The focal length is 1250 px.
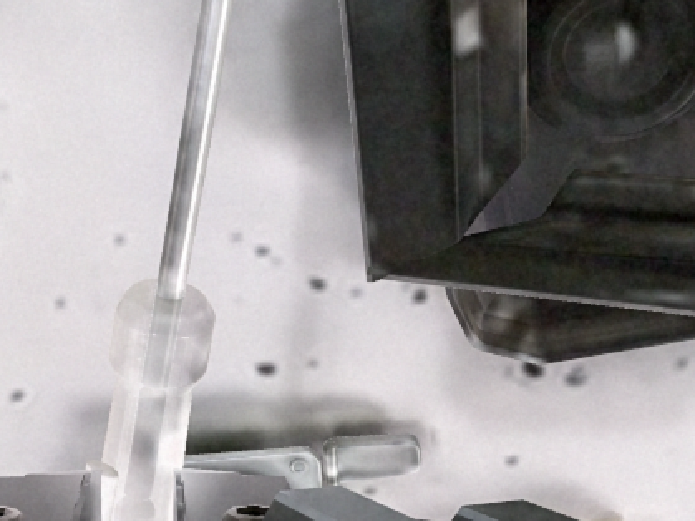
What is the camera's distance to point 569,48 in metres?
0.25

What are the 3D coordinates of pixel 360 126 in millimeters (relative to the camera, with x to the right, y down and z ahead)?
(2, -23, 213)

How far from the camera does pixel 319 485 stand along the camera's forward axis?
276 mm

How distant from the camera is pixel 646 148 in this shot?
10.18 inches

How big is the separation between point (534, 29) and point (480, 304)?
0.198 ft

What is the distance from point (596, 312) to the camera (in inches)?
10.73

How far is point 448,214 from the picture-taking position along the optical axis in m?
0.22

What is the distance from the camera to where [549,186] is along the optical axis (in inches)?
10.28

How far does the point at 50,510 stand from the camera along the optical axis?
0.388 feet

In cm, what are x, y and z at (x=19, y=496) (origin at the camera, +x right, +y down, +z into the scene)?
(-3.3, 2.4, 12.3)

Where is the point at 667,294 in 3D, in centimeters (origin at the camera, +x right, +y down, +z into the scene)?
(5.2, 0.5, 21.6)

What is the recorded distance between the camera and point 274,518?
0.09 m

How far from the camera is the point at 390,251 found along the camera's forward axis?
0.23m
